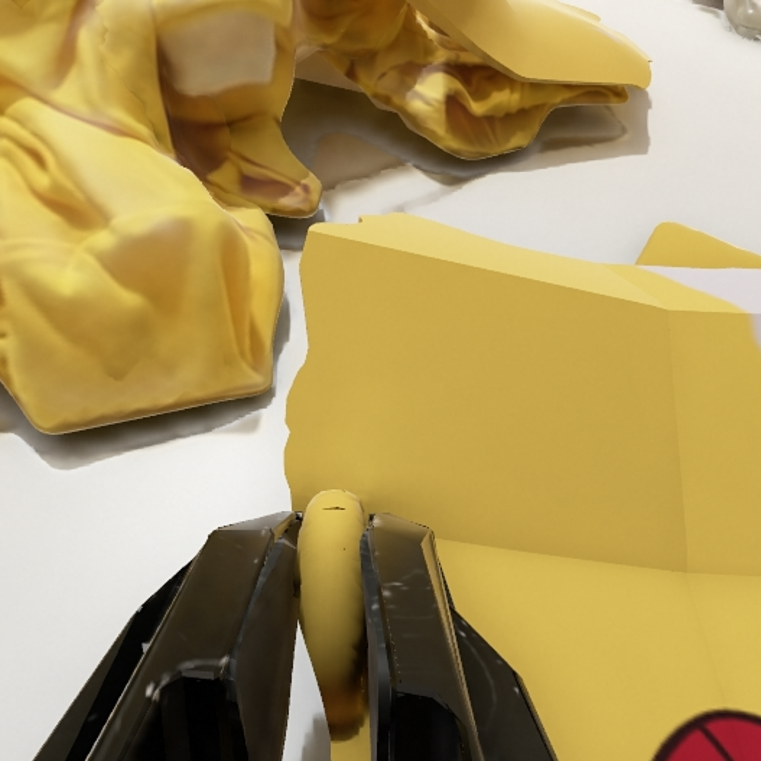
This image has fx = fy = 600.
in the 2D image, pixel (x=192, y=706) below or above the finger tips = below
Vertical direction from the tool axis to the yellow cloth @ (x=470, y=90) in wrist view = up
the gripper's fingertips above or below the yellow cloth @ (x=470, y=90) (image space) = below
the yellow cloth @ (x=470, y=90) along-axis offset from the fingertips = 18.5 cm
